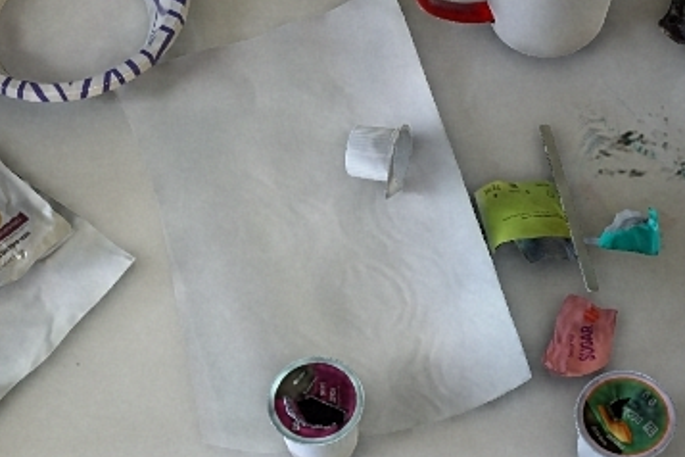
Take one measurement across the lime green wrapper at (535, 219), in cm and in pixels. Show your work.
Physical size ≈ 4.5 cm
Edges: (485, 235), (563, 211)
Size in pixels = √((563 - 485)² + (235 - 211)²) = 82 px
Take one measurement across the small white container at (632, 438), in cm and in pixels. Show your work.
Physical size ≈ 4.7 cm
Edges: (578, 428), (674, 428)
Size in pixels = 674 - 578 = 96 px
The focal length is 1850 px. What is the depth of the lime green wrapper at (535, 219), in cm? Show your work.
Depth = focal length · physical size / size in pixels = 1850 · 4.5 / 82 = 101.5 cm
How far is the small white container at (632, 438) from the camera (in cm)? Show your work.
Depth = focal length · physical size / size in pixels = 1850 · 4.7 / 96 = 90.6 cm
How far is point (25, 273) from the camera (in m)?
1.058
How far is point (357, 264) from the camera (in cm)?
103.6
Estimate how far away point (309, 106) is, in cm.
108.9
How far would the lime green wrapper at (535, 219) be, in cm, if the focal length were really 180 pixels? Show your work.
Depth = focal length · physical size / size in pixels = 180 · 4.5 / 82 = 9.9 cm
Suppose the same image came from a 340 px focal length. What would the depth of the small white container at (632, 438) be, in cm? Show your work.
Depth = focal length · physical size / size in pixels = 340 · 4.7 / 96 = 16.6 cm
